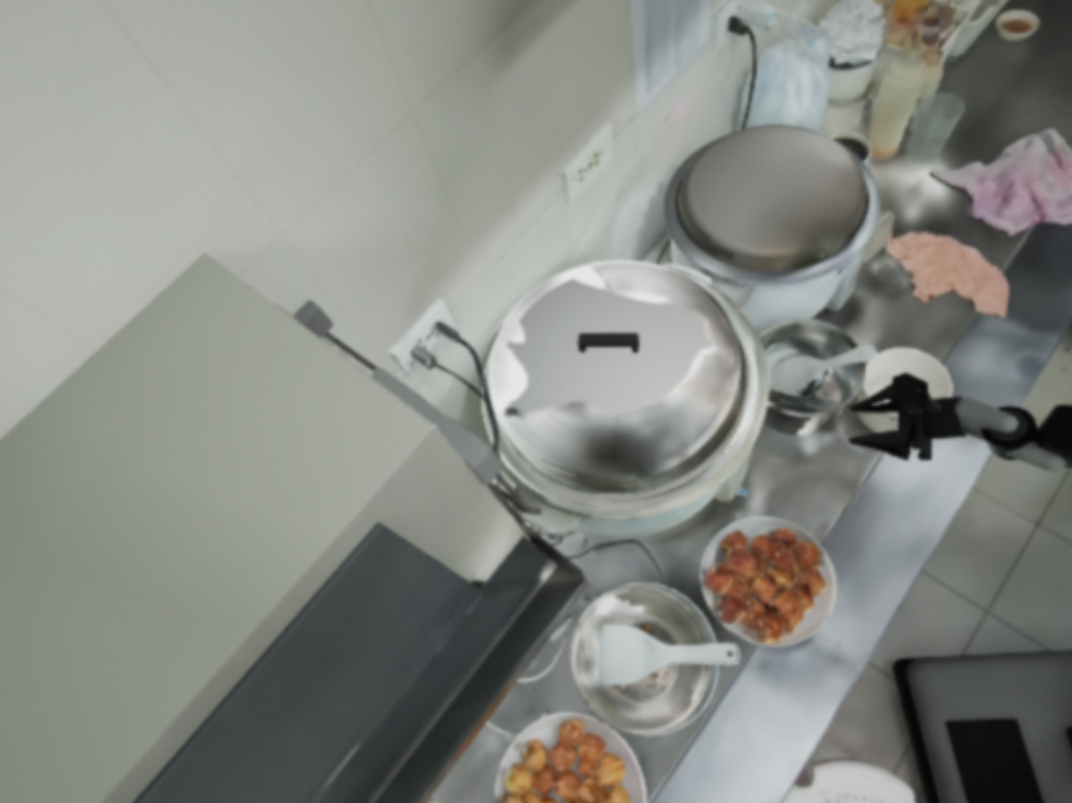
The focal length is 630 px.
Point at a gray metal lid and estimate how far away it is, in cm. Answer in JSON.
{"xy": [786, 190], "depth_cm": 109.4}
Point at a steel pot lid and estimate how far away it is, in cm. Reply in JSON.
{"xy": [581, 359], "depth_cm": 96.7}
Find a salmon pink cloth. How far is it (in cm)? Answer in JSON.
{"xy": [942, 256], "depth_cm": 128.2}
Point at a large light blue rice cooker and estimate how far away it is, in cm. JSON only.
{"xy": [558, 515], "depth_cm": 95.0}
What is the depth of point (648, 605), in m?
1.061
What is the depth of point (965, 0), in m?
1.485
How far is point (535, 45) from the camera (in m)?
0.815
